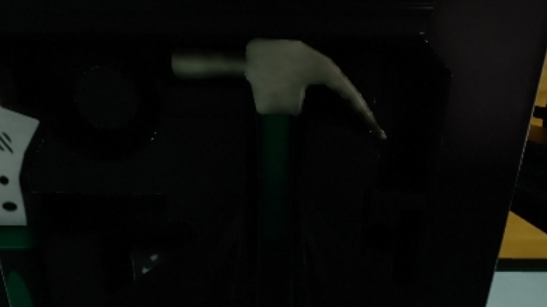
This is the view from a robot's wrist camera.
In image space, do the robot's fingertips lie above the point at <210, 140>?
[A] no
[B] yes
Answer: [A]
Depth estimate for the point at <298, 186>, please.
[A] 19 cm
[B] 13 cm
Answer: [B]
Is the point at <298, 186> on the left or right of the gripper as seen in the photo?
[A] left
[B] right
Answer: [B]
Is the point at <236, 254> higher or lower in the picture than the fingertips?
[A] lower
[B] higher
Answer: [A]
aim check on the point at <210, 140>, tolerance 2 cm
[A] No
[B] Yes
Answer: [A]
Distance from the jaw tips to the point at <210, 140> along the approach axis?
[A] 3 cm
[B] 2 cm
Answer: [B]
